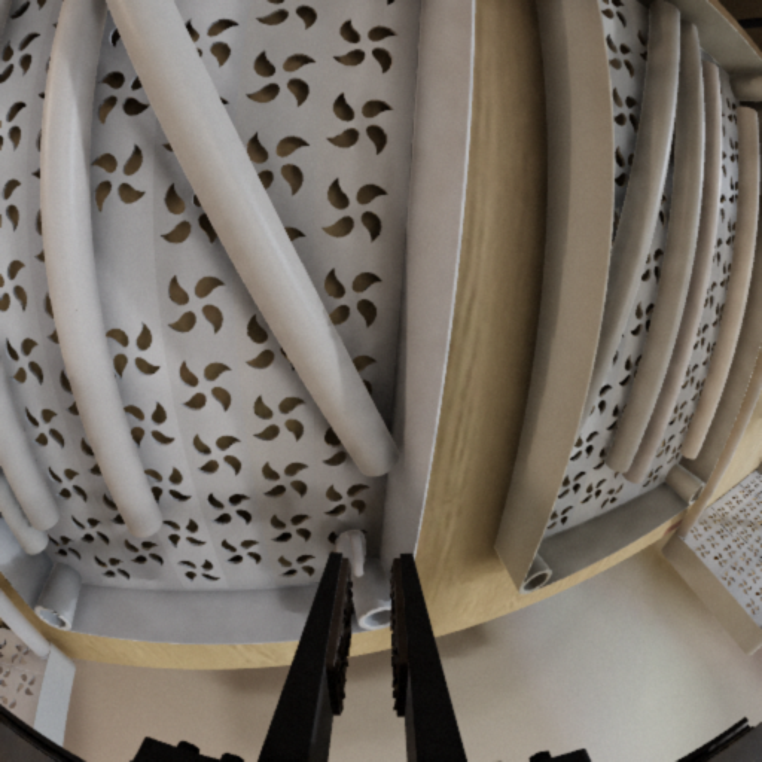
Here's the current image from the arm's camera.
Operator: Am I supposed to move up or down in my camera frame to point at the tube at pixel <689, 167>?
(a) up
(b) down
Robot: a
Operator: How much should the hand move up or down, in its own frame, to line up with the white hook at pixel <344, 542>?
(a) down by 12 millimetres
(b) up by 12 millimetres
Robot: a
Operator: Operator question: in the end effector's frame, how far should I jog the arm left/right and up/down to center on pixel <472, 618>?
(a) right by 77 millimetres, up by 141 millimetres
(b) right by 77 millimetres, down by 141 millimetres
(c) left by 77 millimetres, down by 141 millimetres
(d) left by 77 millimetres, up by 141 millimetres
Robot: b
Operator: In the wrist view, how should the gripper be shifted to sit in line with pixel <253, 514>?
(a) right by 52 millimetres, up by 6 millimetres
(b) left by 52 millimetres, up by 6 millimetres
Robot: b
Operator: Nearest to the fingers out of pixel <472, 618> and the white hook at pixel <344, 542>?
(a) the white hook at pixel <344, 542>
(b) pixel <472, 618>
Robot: a
